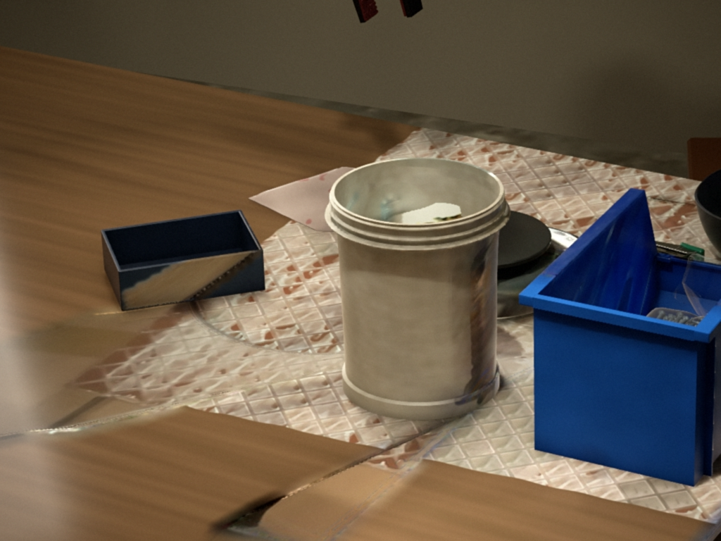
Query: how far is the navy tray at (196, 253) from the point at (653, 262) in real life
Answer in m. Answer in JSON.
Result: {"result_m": 0.44}
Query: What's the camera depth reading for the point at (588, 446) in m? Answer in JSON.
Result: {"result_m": 2.08}
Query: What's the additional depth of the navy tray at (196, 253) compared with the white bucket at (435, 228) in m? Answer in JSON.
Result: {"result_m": 0.37}
